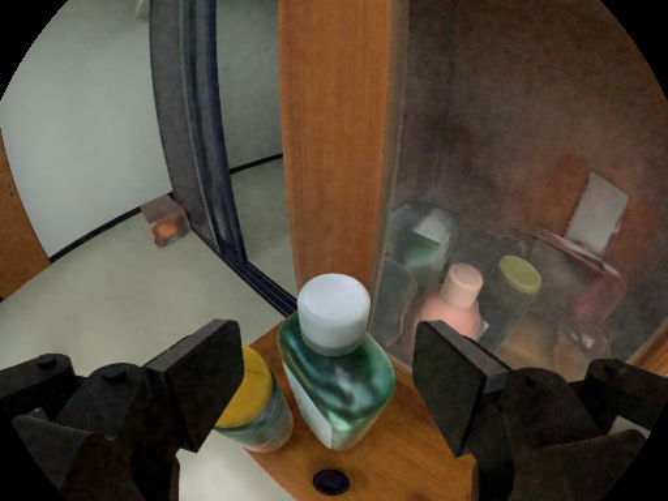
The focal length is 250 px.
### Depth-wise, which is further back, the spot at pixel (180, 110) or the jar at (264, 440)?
The spot at pixel (180, 110), I'd say.

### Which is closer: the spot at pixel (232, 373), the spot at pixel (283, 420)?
I'd say the spot at pixel (232, 373).

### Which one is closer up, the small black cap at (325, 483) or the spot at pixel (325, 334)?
I'd say the spot at pixel (325, 334).

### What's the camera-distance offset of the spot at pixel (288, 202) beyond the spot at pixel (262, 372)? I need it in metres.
I'd say 0.040 metres.

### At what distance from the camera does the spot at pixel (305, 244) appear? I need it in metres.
That's 0.198 metres.

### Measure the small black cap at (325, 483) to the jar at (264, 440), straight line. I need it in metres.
Just about 0.070 metres.

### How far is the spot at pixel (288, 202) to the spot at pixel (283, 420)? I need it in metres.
Somewhere around 0.177 metres.

